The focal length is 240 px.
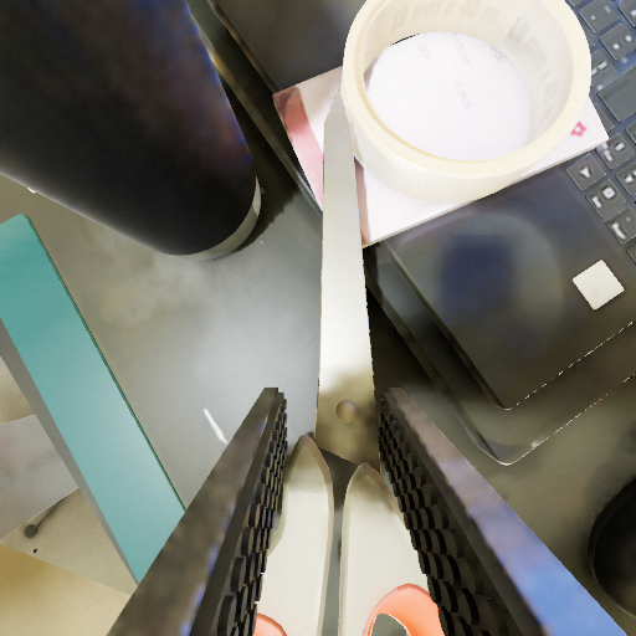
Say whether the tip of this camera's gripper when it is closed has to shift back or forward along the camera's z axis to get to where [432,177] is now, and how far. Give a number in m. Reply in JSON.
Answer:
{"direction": "forward", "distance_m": 0.019}

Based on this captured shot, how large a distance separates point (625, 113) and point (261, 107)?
0.614ft

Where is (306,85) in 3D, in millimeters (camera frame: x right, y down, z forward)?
(-6, -112, 115)

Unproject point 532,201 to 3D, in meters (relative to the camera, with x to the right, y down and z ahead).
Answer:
(0.106, -0.057, 0.118)

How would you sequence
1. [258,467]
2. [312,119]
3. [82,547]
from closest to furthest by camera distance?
[258,467] < [312,119] < [82,547]

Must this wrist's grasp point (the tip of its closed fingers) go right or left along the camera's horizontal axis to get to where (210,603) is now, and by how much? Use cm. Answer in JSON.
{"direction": "left", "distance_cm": 1.6}

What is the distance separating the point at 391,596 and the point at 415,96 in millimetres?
193

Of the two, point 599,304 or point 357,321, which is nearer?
point 357,321

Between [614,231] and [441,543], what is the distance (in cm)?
16.7

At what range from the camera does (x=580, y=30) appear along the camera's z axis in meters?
0.095

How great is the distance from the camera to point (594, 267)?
11.6cm

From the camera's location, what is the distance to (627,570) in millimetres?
124

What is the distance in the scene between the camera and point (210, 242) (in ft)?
0.401

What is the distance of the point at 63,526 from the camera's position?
562mm

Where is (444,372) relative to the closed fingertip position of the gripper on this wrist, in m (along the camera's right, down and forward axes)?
(0.064, -0.004, 0.054)

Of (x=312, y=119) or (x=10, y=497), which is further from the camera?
(x=10, y=497)

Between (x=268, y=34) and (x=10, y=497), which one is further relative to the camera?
(x=10, y=497)

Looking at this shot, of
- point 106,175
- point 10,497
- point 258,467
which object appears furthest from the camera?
point 10,497

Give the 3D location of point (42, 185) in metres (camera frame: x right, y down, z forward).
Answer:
(-0.078, -0.038, 0.068)

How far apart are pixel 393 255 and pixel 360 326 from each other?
0.190 ft

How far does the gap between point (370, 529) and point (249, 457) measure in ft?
0.169

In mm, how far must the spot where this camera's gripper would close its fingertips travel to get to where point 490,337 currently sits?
91

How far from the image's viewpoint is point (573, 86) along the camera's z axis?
94 millimetres

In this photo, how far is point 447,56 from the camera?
115 millimetres

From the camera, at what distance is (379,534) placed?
70 millimetres

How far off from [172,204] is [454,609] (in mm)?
124

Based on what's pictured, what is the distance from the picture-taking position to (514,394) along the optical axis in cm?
11.4
